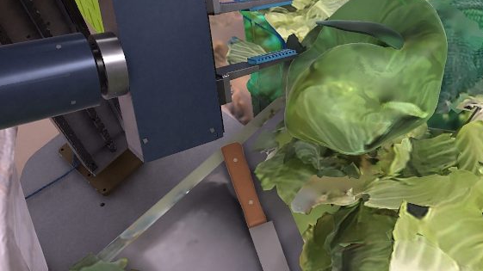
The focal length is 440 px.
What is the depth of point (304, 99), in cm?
40.2
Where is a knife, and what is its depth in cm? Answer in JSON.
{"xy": [263, 243], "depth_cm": 47.0}
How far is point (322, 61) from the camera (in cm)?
40.8
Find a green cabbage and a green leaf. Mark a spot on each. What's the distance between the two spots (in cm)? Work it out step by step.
Green cabbage: at (356, 89), depth: about 39.7 cm
Green leaf: at (357, 26), depth: about 43.1 cm
Gap in the image plane: about 6.3 cm
Depth gap = 43.1 - 39.7 = 3.4 cm
Total distance = sqrt(gap in the image plane^2 + depth gap^2) = sqrt(6.3^2 + 3.4^2) = 7.2 cm
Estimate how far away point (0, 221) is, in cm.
57.1
